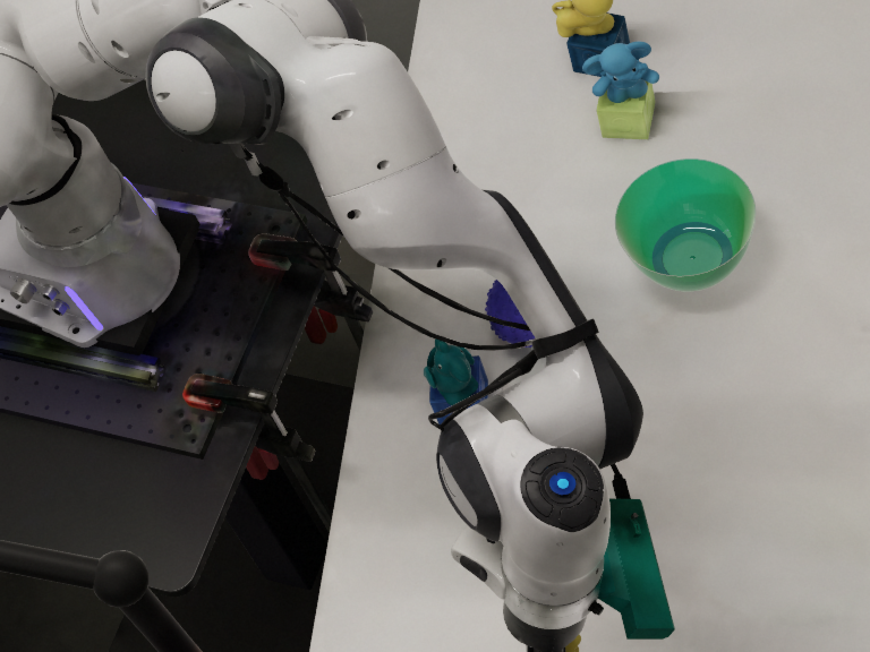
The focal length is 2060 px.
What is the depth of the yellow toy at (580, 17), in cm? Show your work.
Actual size ≈ 6.6 cm
Opposite edges: (556, 19), (612, 16)
Size in pixels = √((612 - 556)² + (19 - 16)²) = 56 px
Distance from the camera = focal length × actual size / size in pixels = 2060 × 6.6 / 56 = 242.8 cm
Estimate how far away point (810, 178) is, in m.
2.284
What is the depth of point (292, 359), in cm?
319.7
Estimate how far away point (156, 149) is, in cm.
236.7
